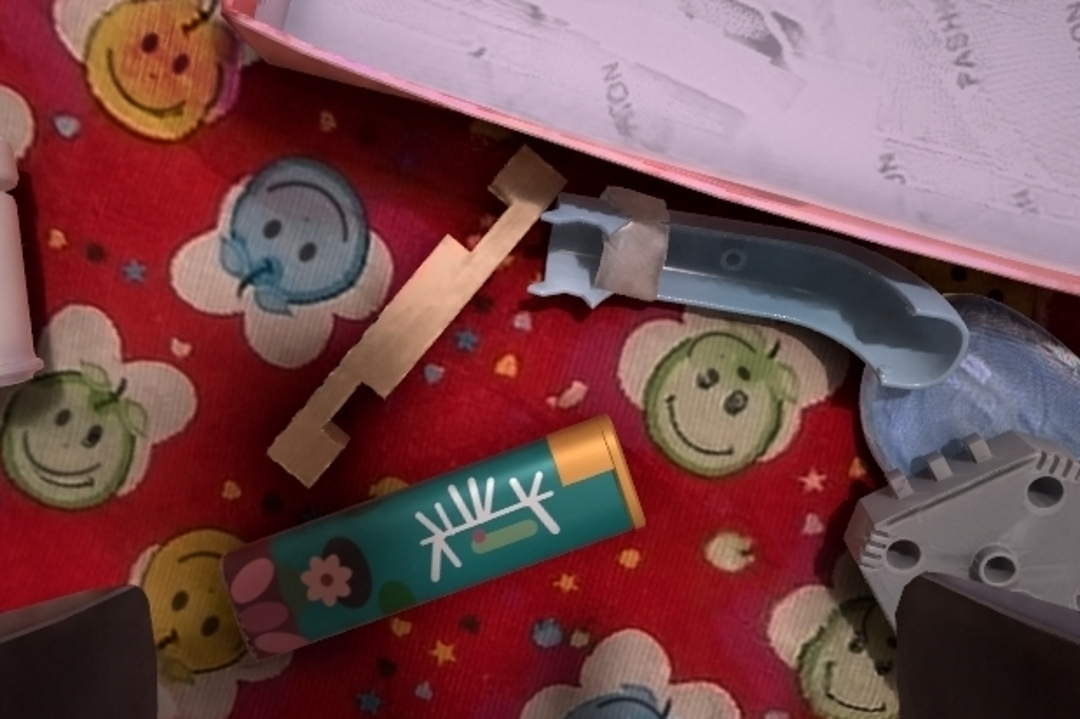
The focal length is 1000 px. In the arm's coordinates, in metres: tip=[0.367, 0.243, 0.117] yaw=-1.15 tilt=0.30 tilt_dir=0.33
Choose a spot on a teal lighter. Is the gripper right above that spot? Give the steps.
Teal lighter: pixel (595, 487)
Where the gripper would land: (495, 484)
Gap right in the image: about 0.018 m
Gap up in the image: about -0.001 m
Image right, in the arm's axes = (cos(yaw), sin(yaw)) = (cos(-1.15), sin(-1.15)) = (0.408, -0.913)
Image up, in the arm's axes = (-sin(yaw), cos(yaw)) = (0.913, 0.408)
Move = gap right * image right + gap up * image up = 0.018 * (0.408, -0.913) + (-0.001) * (0.913, 0.408) = (0.006, -0.017) m
Target = tip + move = (0.367, 0.243) + (0.006, -0.017) = (0.373, 0.226) m
Length of the move = sqrt(0.006^2 + (-0.017)^2) = 0.018 m
Lined up (within 0.02 m)? 0.018 < 0.02, so yes
